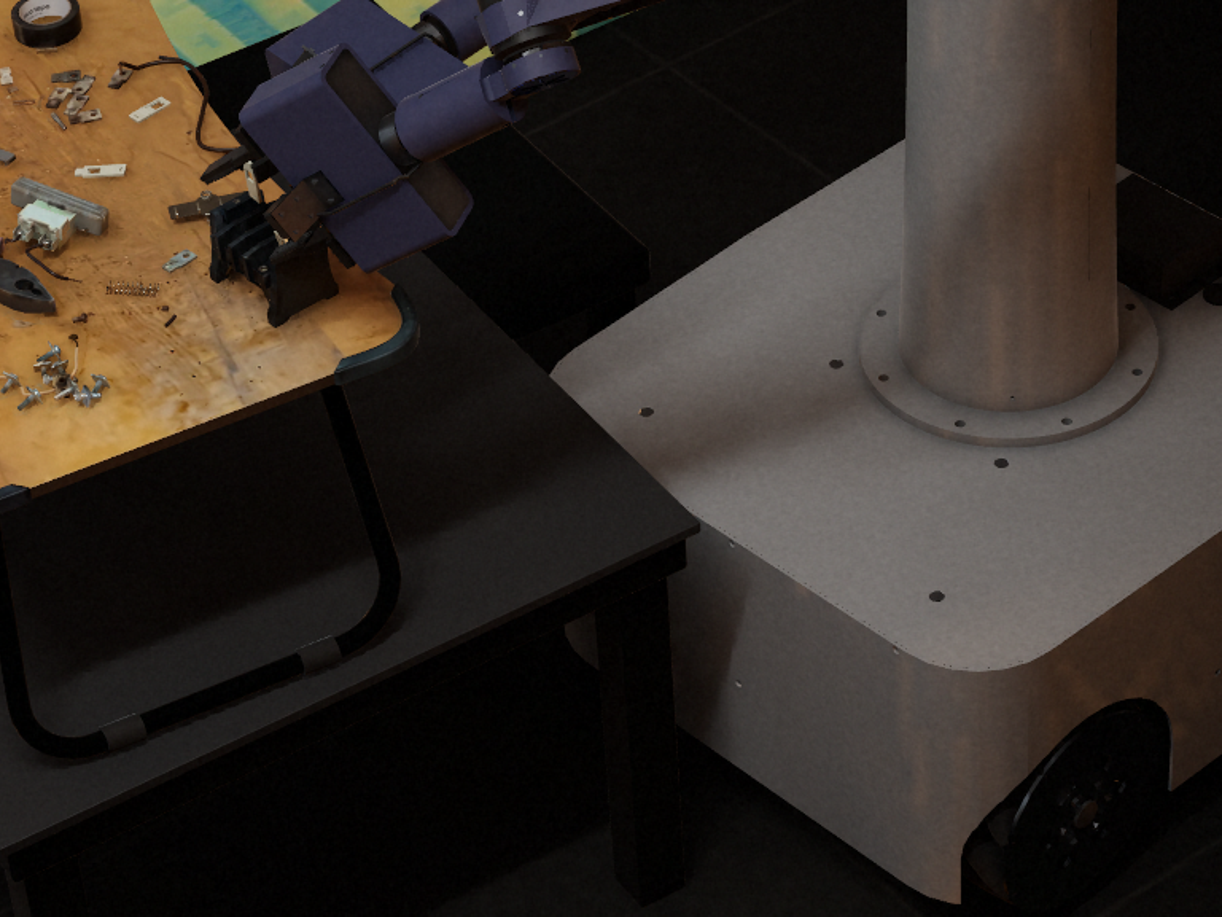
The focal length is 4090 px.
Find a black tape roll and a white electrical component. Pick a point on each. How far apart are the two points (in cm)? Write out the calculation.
Black tape roll: at (70, 10), depth: about 324.1 cm
White electrical component: at (46, 215), depth: about 302.5 cm
Gap across the image: about 17.5 cm
Depth gap = 324.1 - 302.5 = 21.6 cm
Straight-line distance = sqrt(gap across the image^2 + depth gap^2) = sqrt(17.5^2 + 21.6^2) = 27.8 cm
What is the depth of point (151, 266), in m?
3.01
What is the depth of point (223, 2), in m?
4.48
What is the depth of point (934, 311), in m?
3.34
